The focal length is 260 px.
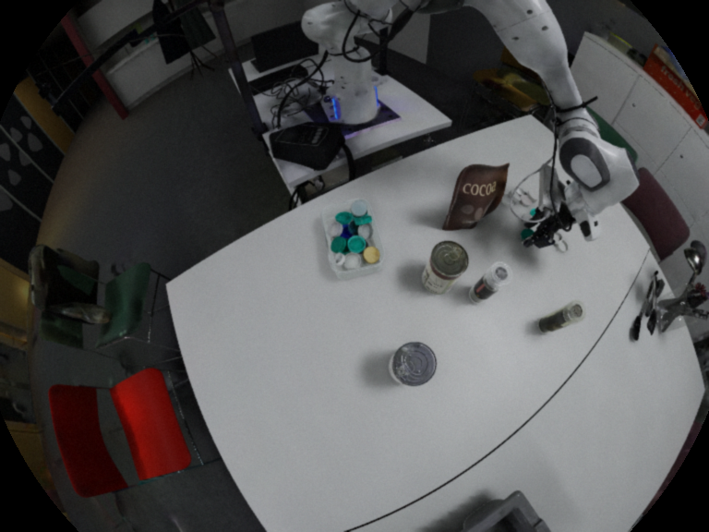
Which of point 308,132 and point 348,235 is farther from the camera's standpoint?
point 308,132

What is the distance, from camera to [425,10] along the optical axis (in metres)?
0.26

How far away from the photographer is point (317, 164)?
2.237 ft

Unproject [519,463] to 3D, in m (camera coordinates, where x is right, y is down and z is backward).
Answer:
(0.361, 0.432, -0.383)

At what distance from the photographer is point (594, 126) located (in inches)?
11.99

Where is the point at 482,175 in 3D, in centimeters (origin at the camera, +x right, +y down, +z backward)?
(26.6, -18.7, -48.3)

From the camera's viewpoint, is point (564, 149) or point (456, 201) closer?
point (564, 149)

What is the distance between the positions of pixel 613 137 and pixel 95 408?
9.427 feet

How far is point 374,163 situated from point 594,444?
4.180ft

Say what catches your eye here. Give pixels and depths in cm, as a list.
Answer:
- shaker (503, 278): 42.3 cm
- plum chair (645, 200): 74.1 cm
- brown pouch (483, 188): 50.4 cm
- red chair (141, 397): 73.5 cm
- open laptop (292, 35): 90.1 cm
- tin can (409, 372): 40.2 cm

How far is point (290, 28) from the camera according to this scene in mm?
852

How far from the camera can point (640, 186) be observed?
2.411 feet

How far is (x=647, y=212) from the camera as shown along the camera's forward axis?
759 mm

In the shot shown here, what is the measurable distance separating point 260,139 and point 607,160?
38.29 inches

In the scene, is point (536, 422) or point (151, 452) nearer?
point (536, 422)

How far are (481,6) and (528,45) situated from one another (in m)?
0.10

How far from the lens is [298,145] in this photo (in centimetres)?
65.7

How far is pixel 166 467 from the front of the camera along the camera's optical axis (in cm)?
61.0
